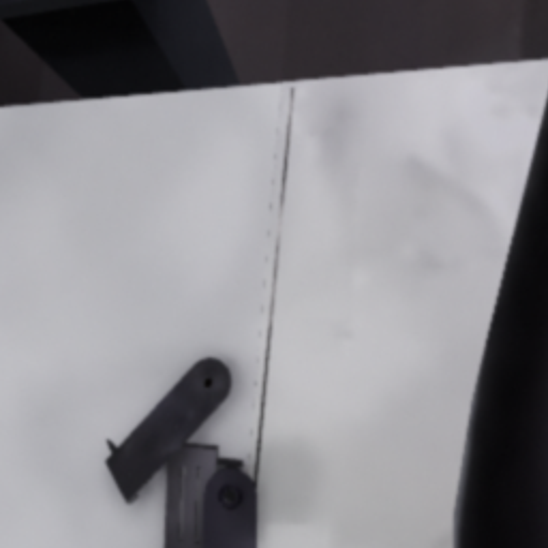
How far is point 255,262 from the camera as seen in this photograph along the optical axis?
256 mm

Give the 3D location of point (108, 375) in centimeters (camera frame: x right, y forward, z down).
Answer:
(-11.0, 25.7, 6.7)

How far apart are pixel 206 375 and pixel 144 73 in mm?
371

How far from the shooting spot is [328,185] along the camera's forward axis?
0.258 meters

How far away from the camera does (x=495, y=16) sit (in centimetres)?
103.4

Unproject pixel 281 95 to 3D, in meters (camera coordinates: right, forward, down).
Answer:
(0.000, 0.274, -0.106)

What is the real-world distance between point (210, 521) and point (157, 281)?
0.474 feet

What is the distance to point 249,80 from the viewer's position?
3.627 feet

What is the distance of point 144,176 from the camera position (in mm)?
280

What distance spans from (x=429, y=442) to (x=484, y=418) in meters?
0.181

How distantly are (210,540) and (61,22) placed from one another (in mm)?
449

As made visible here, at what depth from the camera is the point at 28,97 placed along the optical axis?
1.219m

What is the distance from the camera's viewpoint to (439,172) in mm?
250

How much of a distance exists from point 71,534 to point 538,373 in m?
0.288

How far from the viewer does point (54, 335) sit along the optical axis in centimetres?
26.9

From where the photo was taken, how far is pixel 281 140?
0.269 meters

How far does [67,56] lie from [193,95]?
25.1cm

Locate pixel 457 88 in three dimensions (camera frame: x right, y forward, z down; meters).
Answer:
(0.095, 0.257, -0.098)
